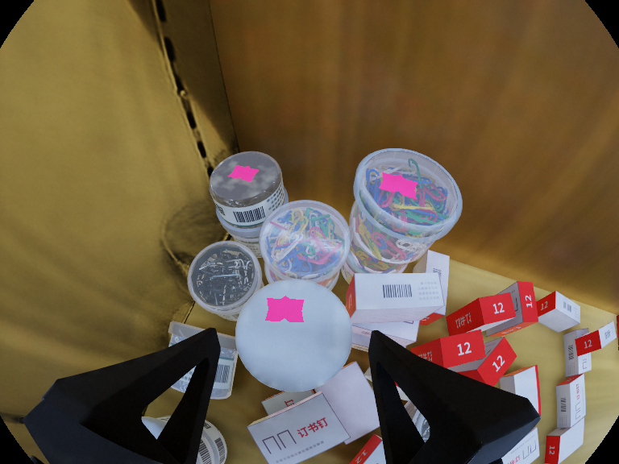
<question>Forward gap along the gripper's pointing direction between gripper tips and the small box at (376, 304) (centimetres)?</question>
<answer>2.1 cm</answer>
<question>Forward gap along the gripper's pointing direction between gripper tips and the small tub at (254, 176) (centimetres)?</question>
<answer>8.0 cm</answer>
<question>Forward gap along the gripper's pointing direction between gripper tips and the point at (504, 331) (centimetres)?</question>
<answer>3.9 cm</answer>
